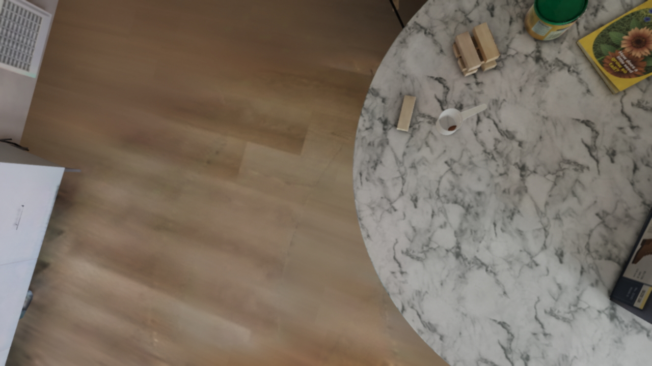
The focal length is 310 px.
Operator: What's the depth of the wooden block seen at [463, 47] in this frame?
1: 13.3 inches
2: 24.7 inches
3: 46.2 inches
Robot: 2
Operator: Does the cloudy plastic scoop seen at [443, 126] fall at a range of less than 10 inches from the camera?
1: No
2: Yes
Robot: 1
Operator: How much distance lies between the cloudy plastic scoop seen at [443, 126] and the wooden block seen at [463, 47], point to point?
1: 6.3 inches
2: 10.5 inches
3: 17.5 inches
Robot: 1
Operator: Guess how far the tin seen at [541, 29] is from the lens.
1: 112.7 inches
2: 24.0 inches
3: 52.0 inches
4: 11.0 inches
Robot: 2
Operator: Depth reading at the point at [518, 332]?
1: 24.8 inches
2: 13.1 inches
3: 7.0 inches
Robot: 1
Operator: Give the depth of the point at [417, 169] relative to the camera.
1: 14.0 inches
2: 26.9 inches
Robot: 2
